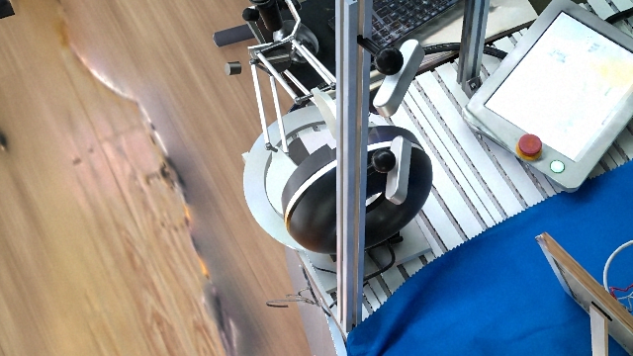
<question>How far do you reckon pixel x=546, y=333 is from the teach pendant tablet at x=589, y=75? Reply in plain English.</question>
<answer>roughly 48 cm</answer>
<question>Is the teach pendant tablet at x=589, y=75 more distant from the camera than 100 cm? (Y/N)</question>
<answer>Y</answer>
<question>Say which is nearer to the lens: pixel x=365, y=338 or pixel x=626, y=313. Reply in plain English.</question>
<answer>Pixel x=626, y=313 is the nearer one.</answer>
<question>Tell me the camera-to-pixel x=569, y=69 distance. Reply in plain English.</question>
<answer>It's about 230 cm away.</answer>
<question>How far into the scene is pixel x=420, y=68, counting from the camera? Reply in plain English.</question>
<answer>About 238 cm.</answer>
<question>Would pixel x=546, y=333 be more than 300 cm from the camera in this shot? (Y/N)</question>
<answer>N</answer>
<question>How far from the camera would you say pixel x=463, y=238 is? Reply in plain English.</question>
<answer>The depth is 220 cm.</answer>
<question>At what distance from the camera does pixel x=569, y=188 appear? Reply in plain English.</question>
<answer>Estimated at 219 cm.</answer>
